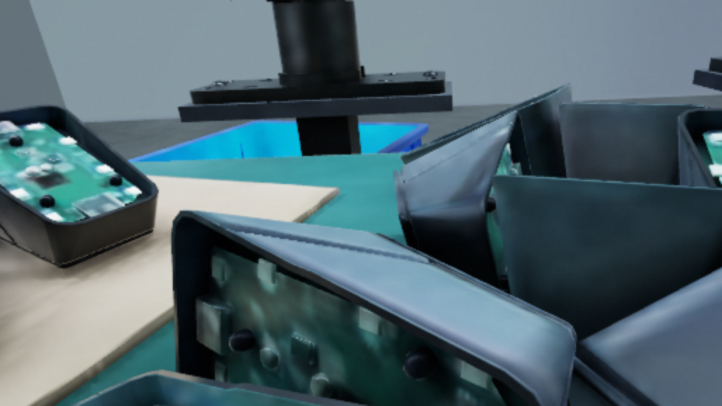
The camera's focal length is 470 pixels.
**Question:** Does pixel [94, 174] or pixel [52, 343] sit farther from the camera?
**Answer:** Pixel [94, 174].

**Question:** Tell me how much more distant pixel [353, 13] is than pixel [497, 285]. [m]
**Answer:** 0.279 m.

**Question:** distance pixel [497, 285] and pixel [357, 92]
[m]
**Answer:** 0.289 m.

